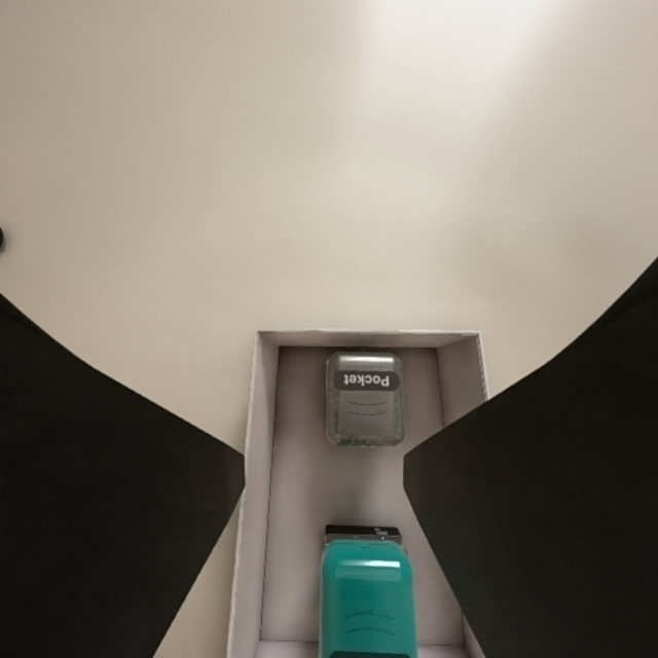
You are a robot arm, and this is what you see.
point <298, 372> distance to camera ... 15.4 centimetres.
point <260, 435> or point <577, 382> farther away ... Point <260, 435>.
range to the grey case @ <350, 404> ... 11.1 centimetres.
point <293, 465> distance from viewpoint ... 14.1 centimetres.
depth reading for point <214, 488> ... 5.8 centimetres.
camera depth of point <586, 591> ... 2.5 centimetres.
camera range to point <280, 439> ... 14.4 centimetres.
